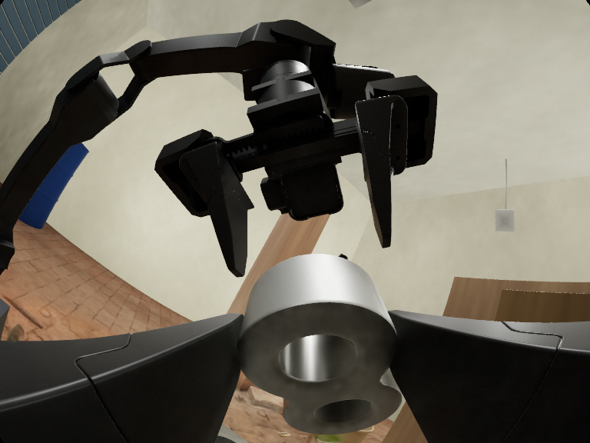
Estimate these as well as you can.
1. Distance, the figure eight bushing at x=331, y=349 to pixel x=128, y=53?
35.7 centimetres.
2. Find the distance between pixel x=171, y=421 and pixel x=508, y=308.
69.0 centimetres.
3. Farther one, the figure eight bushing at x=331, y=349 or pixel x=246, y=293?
Pixel x=246, y=293.
